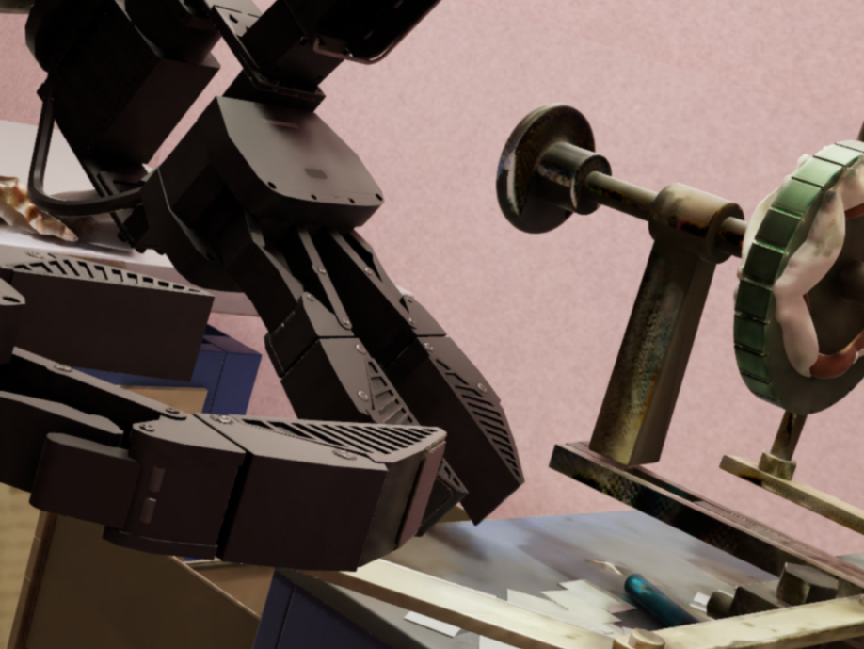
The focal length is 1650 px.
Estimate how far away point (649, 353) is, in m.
0.63
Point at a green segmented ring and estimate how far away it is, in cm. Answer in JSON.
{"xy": [820, 229], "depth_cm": 55.7}
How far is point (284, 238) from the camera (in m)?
0.65
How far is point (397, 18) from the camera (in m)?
0.67
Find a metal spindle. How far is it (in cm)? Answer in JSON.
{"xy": [536, 177], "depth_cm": 66.8}
